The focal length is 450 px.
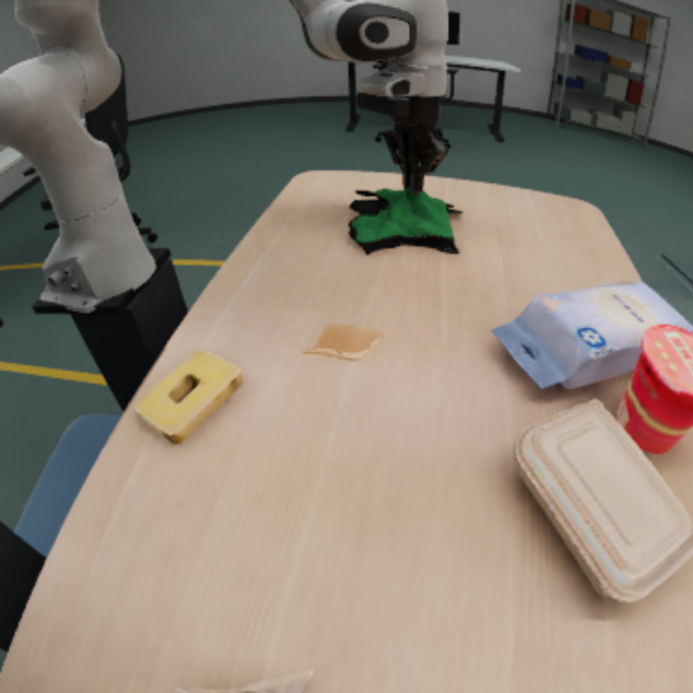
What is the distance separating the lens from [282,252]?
71.4 centimetres

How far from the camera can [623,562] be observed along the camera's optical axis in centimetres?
26.5

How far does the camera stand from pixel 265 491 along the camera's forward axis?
390mm

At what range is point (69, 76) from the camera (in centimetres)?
43.0

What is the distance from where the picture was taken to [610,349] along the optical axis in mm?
432

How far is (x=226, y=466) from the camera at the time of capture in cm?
41.2

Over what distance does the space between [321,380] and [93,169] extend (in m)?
0.435

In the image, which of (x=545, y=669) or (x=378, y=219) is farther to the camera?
(x=378, y=219)

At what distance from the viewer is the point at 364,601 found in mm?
310

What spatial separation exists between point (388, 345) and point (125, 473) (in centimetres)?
32.9

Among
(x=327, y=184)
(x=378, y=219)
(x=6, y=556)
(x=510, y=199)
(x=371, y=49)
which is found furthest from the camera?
(x=327, y=184)

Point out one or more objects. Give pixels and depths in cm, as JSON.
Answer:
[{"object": "green cloth", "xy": [408, 210], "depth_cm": 72.7}, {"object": "red container", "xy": [645, 421], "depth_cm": 38.6}, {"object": "yellow sponge", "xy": [206, 395], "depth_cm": 45.6}]

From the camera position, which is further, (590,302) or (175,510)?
(590,302)

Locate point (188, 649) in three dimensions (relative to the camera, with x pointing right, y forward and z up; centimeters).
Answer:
(-12.7, 27.8, -23.2)

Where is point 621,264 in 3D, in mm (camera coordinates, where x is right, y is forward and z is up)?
(489, 698, 165)

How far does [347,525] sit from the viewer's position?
0.362 metres

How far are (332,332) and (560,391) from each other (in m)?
0.281

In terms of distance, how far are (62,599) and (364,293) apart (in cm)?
51.5
